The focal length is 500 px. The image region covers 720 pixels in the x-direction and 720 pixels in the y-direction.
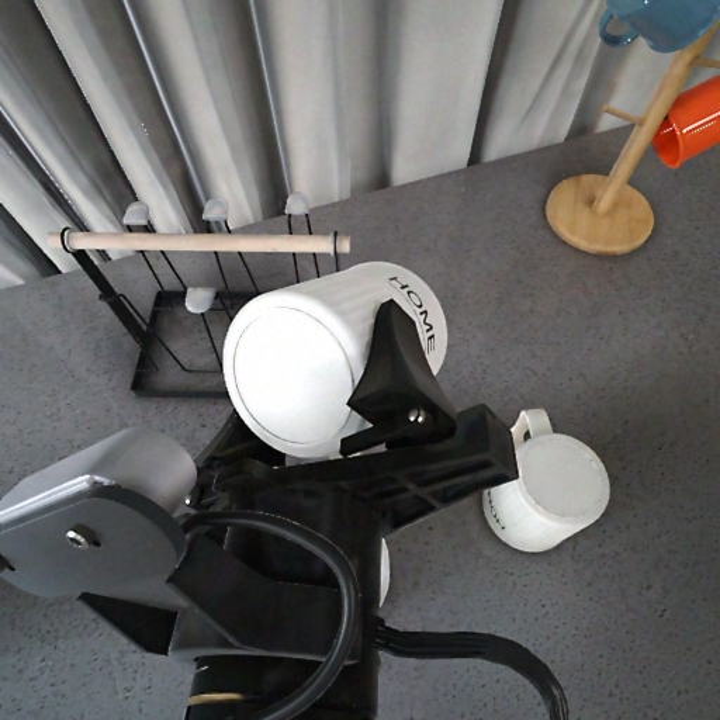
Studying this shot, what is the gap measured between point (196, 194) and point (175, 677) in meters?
0.560

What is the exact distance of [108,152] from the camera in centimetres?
59.7

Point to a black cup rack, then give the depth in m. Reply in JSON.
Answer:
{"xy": [96, 241], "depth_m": 0.405}

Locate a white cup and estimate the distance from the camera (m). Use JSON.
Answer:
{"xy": [556, 474], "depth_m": 0.388}

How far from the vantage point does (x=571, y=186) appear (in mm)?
656

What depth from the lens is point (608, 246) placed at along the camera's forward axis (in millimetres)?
607

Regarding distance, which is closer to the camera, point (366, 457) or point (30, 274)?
point (366, 457)

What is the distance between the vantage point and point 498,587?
1.441ft

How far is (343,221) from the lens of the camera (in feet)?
2.127

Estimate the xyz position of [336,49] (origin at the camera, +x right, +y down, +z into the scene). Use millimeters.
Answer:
(-22, -296, 478)

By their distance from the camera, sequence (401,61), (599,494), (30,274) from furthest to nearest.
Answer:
(30,274)
(401,61)
(599,494)

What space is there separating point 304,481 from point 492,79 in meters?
0.627

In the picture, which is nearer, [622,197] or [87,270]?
[87,270]

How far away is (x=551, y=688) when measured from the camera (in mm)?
133

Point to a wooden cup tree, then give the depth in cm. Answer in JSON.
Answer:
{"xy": [605, 227], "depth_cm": 62.2}

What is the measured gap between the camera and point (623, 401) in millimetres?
523

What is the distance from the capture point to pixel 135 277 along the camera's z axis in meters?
0.608

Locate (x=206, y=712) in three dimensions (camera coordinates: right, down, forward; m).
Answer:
(-0.041, 0.093, 0.132)

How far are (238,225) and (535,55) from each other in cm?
40.5

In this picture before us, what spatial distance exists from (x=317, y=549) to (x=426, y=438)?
0.200 ft
